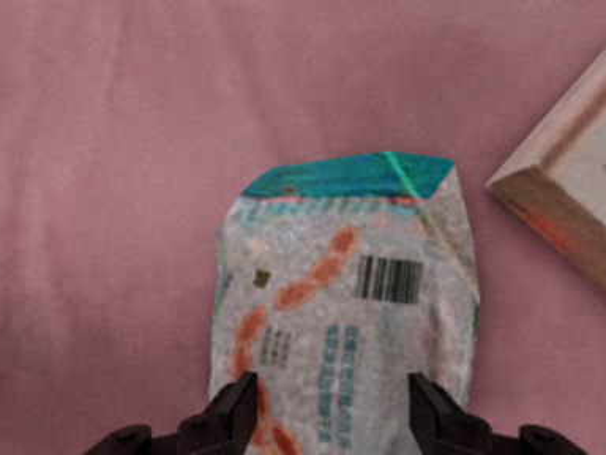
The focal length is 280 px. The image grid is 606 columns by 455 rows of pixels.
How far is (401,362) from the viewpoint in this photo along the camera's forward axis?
0.12 meters

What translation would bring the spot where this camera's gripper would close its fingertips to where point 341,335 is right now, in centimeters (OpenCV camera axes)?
(0.4, -2.8, -0.5)

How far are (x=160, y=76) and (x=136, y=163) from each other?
5.2 centimetres

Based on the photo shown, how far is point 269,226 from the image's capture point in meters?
0.15

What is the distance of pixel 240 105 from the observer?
165 millimetres

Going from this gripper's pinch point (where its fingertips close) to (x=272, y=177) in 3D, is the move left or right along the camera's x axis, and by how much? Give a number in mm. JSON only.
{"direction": "left", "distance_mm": 30}

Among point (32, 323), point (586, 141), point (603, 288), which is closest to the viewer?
point (586, 141)

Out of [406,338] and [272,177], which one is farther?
[272,177]

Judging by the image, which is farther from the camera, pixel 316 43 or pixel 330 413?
pixel 316 43

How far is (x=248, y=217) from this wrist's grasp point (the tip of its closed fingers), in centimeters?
9.5

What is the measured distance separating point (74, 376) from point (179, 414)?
0.192 ft

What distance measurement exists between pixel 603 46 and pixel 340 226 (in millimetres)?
185

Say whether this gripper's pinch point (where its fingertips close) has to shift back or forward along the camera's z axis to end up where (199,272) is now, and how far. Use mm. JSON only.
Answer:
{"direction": "forward", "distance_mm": 30}

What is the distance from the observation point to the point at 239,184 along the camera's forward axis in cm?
16.1

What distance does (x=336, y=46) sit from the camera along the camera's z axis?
0.16 meters

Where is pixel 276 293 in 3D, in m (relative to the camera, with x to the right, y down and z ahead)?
(-0.011, 0.031, 0.136)

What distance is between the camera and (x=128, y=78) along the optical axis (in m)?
0.17

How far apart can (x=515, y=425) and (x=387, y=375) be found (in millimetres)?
85

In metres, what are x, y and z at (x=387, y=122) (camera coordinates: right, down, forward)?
(0.048, -0.059, 0.156)

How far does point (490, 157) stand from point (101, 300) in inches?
8.88

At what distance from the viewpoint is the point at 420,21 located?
159 millimetres

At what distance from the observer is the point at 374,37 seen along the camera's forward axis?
0.16 meters

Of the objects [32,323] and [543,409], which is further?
[32,323]

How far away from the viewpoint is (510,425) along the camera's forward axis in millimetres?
138

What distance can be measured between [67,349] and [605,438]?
0.933 feet

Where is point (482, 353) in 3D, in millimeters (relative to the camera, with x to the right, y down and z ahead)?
(95, 66, 142)

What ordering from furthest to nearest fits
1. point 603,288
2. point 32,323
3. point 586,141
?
point 32,323 > point 603,288 > point 586,141
